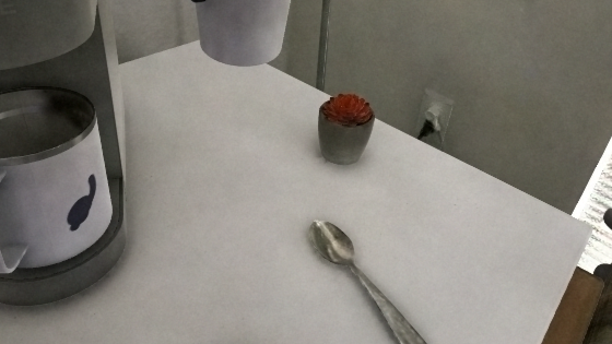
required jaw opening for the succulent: 58 millimetres.
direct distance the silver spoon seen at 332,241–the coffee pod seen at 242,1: 296 millimetres.
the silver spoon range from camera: 438 millimetres.
